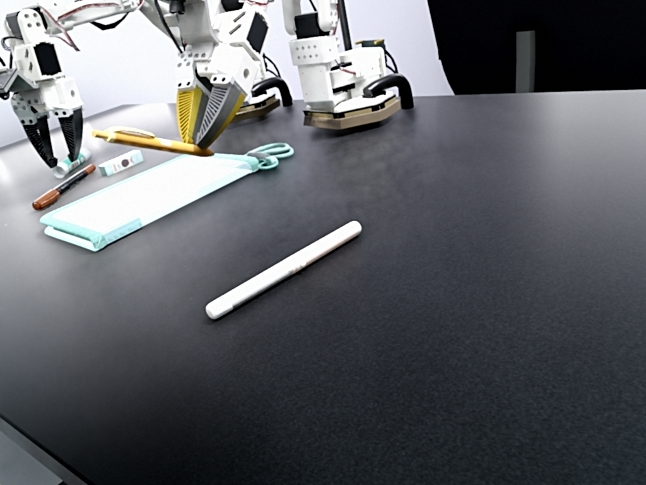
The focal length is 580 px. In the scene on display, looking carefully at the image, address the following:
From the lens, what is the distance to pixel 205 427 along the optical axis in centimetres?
28.8

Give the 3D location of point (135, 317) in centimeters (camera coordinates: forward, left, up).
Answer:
(40.5, 13.1, -5.3)

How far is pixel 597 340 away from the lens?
0.955ft

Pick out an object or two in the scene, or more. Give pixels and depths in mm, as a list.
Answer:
- white pen [226, 304]: 380 mm
- teal pouch [172, 191]: 597 mm
- yellow pen [135, 141]: 461 mm
- white eraser [124, 163]: 779 mm

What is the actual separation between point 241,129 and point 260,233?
0.402 m

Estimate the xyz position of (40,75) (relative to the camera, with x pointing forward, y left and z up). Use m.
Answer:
(0.648, 0.316, 0.187)

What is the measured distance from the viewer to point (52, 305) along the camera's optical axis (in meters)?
0.449

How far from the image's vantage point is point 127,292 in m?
0.444

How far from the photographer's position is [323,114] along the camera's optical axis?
2.388 feet

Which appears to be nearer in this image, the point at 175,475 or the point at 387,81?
the point at 175,475

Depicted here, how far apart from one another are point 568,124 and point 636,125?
0.207 feet

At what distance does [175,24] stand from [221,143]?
283mm

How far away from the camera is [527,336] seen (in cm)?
30.4

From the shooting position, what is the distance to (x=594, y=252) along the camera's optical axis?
0.364 metres

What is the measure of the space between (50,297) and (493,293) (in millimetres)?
340

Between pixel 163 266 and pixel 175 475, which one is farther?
pixel 163 266

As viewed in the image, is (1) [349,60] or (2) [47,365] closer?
(2) [47,365]

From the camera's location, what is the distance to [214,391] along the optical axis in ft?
1.031
